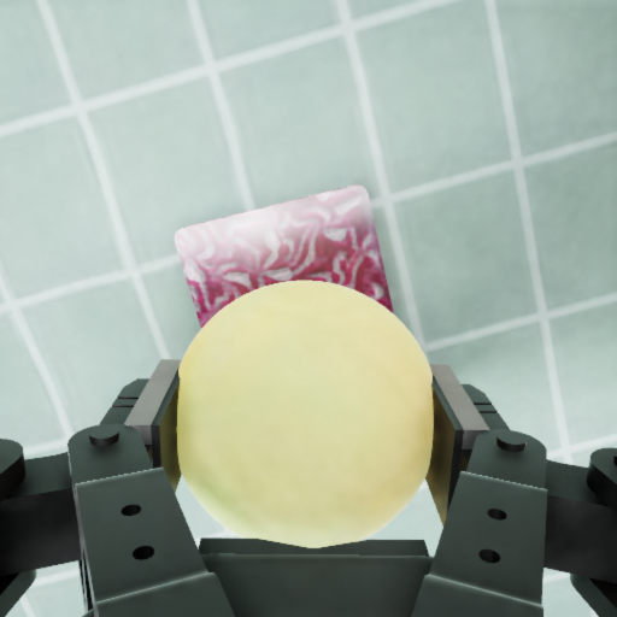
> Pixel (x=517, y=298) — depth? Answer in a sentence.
The distance between the camera and pixel (x=517, y=298) comes out to 19.1 centimetres.
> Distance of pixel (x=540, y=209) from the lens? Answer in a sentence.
Along the camera's viewing axis, pixel (x=540, y=209) is 18.3 centimetres out.
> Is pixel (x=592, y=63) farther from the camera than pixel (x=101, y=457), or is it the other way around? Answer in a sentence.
Depth comparison of pixel (x=592, y=63) and pixel (x=101, y=457): the farther is pixel (x=592, y=63).
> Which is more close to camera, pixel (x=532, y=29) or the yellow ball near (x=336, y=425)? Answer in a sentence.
Of pixel (x=532, y=29) and the yellow ball near (x=336, y=425), the camera is closer to the yellow ball near (x=336, y=425).
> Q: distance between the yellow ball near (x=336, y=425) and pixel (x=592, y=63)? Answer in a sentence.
distance from the yellow ball near (x=336, y=425) to pixel (x=592, y=63) is roughly 12.7 centimetres
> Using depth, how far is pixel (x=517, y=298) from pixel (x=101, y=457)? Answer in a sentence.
From pixel (x=517, y=298) to pixel (x=101, y=457) it is 13.4 centimetres.
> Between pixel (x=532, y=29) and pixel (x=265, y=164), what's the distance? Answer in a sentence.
The real-world distance between pixel (x=532, y=29) and pixel (x=265, y=164) is approximately 8.0 centimetres.
